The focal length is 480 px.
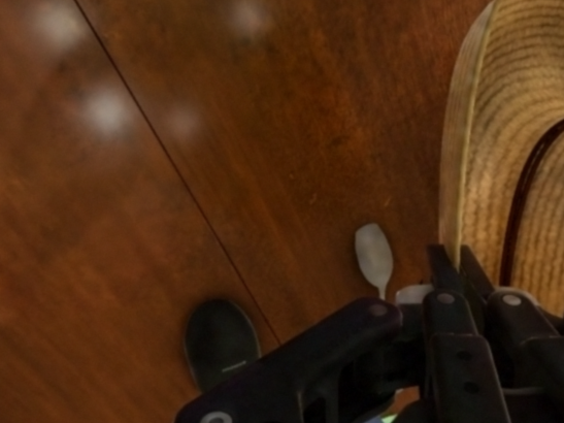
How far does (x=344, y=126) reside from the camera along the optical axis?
42.8 cm

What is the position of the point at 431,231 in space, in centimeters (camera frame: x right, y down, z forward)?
(17.1, 2.3, 50.4)

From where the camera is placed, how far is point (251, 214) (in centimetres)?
41.9

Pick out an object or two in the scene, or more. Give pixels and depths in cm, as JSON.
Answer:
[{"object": "silver spoon", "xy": [378, 250], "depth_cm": 46.2}]

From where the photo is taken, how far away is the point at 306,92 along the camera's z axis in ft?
1.33

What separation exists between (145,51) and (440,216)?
26.3 centimetres

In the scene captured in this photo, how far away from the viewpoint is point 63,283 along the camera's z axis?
38.1cm

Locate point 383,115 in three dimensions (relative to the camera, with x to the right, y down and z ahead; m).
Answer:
(0.101, -0.089, 0.439)

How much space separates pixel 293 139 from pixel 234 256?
11.2 centimetres

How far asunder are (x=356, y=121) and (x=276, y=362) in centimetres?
35.8

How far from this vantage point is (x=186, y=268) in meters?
0.41

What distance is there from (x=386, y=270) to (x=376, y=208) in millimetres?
63

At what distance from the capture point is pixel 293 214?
17.10 inches

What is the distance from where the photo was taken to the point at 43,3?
0.33m

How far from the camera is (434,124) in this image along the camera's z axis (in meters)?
0.46
